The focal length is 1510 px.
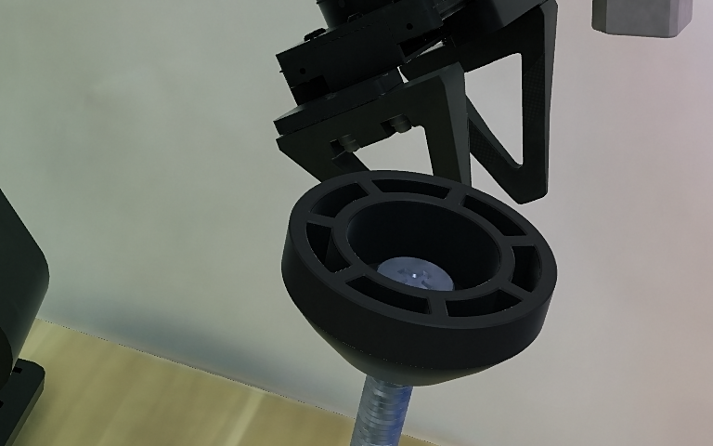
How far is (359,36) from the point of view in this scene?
52.5 centimetres

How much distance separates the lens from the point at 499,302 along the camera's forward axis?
30.3cm

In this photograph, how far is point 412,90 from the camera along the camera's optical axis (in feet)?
1.654

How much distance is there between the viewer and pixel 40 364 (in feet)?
2.849

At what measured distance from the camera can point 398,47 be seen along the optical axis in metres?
0.522

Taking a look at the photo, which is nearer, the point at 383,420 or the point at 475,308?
the point at 475,308

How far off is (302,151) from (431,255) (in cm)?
20.6

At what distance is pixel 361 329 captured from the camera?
0.291 metres

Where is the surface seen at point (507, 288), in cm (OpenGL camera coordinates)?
(3.0, -1.3, -30.2)

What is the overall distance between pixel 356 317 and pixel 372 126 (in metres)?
0.232

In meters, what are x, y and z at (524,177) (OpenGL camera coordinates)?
(0.069, 0.019, -0.623)

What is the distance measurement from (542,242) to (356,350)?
0.166 feet

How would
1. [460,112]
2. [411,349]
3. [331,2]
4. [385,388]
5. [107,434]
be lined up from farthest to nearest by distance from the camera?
[107,434]
[331,2]
[460,112]
[385,388]
[411,349]

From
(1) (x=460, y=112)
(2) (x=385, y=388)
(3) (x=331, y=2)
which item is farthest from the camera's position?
(3) (x=331, y=2)

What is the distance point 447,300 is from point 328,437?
578 millimetres

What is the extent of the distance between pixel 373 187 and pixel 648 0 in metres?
0.224

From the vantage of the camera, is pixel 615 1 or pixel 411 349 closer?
pixel 411 349

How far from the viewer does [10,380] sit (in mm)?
816

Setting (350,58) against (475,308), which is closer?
(475,308)

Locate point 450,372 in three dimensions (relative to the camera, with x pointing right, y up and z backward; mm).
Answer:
(18, -29, -295)

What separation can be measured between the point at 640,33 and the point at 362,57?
0.096 meters

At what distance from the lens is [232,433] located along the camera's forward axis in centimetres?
85.0

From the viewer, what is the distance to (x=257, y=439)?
0.849 m
